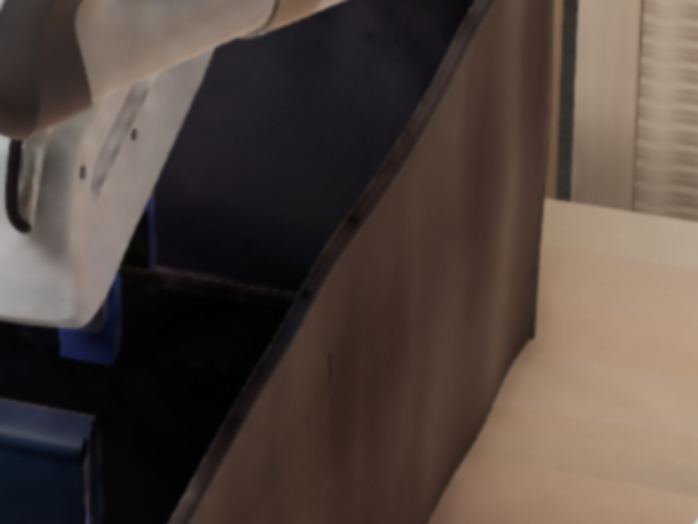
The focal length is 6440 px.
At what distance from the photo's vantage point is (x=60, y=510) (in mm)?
2253

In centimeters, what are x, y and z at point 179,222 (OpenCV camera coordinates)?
(-6.7, -1.5, 253.5)

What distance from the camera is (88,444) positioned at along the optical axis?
7.395ft

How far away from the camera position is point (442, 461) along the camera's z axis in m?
2.44

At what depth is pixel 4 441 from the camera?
7.347 ft

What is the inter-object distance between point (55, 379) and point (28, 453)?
0.247 feet

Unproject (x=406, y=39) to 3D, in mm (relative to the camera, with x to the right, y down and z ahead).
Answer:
(22, -85, 2450)

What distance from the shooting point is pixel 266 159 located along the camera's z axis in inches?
98.63

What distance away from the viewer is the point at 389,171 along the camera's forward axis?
2.26 m

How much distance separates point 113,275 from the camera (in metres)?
2.18

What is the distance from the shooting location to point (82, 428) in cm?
223.8

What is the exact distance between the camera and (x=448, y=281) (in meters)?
2.37

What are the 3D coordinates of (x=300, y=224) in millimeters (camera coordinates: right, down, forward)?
(-19, -15, 2519)
